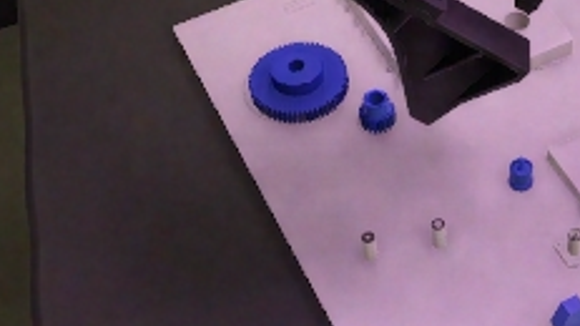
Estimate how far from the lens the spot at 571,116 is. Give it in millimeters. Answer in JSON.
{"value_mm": 742}
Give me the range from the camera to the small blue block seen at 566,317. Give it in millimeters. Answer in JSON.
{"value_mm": 630}
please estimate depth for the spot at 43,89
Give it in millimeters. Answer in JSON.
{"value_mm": 819}
